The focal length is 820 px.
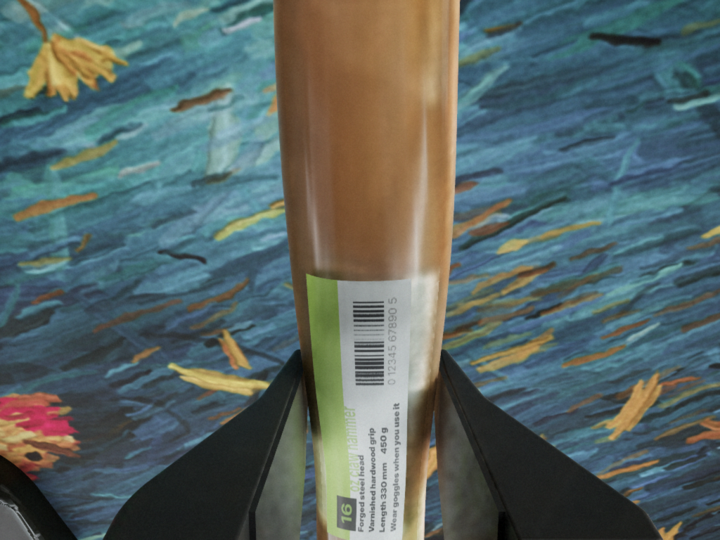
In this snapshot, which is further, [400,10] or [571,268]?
[571,268]

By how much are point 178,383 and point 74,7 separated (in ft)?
0.443

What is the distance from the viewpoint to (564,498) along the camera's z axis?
124mm

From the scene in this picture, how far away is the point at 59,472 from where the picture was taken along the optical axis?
1.045ft

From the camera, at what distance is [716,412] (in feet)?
0.990

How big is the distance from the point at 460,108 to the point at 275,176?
5.7 cm

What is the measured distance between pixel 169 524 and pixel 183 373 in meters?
0.174

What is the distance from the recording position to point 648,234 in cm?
25.3

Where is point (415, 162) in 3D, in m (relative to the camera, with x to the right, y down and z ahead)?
(0.009, -0.018, 0.139)

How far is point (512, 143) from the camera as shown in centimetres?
23.4

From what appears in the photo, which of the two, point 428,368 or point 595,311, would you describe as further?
point 595,311

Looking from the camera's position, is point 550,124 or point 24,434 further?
point 24,434

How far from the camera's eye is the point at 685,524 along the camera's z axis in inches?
13.47

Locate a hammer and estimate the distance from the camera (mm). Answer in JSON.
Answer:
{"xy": [368, 69], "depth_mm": 128}

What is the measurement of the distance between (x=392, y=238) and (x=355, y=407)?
4.3 centimetres

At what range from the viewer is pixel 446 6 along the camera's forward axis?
12.6 centimetres

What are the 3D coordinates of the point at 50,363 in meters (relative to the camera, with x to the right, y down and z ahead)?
(-0.107, 0.032, 0.284)

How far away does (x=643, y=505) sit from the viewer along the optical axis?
334 mm
